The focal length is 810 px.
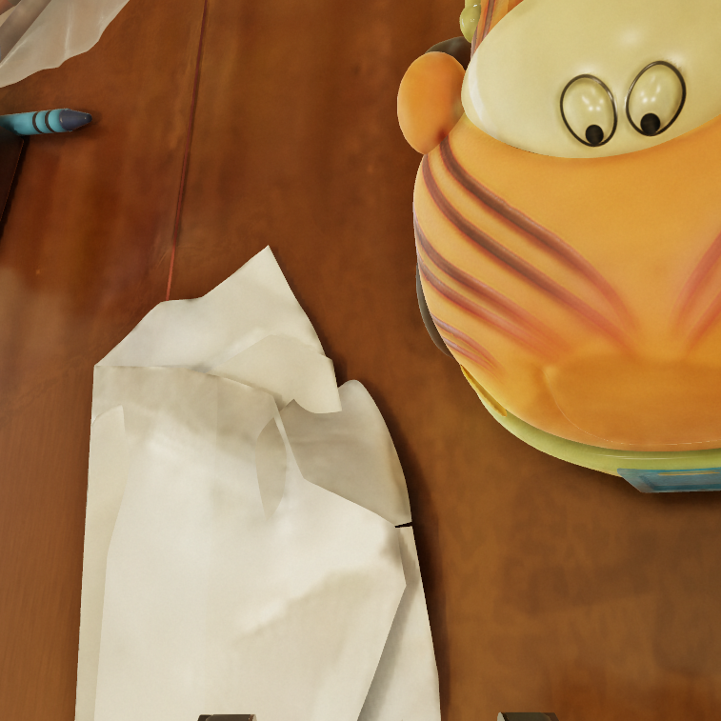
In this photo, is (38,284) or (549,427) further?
(38,284)

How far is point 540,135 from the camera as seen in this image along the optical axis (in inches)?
4.49

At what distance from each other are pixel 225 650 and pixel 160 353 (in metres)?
0.084

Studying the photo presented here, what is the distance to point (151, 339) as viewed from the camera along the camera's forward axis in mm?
226

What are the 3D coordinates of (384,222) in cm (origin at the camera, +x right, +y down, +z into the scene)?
(0.6, -3.4, 20.2)

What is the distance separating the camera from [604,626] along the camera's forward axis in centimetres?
15.0

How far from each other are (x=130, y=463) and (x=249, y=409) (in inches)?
1.60

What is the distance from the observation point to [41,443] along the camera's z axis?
0.815 ft

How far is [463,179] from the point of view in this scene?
12.3cm

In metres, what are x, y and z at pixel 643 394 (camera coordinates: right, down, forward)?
(0.040, 0.005, 0.115)

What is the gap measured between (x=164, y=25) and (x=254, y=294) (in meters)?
0.118

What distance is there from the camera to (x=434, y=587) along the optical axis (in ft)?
0.556

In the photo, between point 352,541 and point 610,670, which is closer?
point 610,670

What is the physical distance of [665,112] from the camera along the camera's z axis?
105mm

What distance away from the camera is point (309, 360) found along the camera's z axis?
197 millimetres

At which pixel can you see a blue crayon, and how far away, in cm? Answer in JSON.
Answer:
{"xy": [57, 120], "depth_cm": 27.7}

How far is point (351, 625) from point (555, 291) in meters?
0.085

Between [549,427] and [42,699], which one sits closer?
[549,427]
